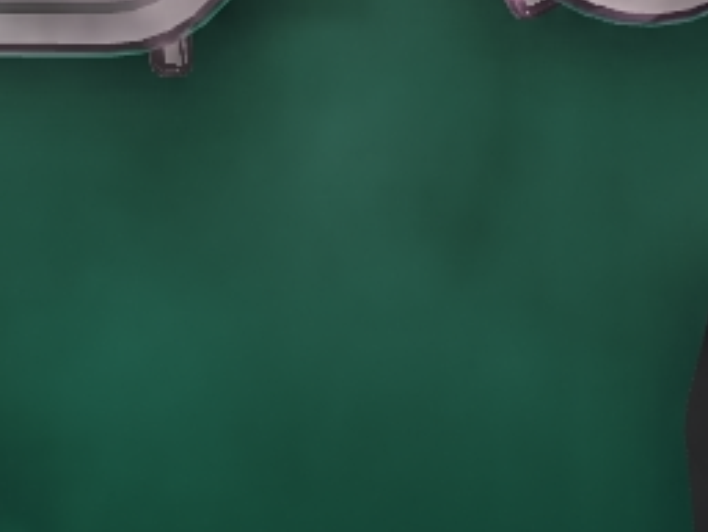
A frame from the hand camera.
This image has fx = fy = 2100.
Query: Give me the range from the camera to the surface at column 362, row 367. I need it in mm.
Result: 160
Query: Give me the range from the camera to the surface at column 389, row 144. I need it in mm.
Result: 153
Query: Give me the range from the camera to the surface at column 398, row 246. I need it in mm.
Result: 156
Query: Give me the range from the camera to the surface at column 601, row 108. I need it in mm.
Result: 153
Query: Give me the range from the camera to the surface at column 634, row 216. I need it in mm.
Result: 157
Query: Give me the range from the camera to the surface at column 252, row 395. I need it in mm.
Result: 160
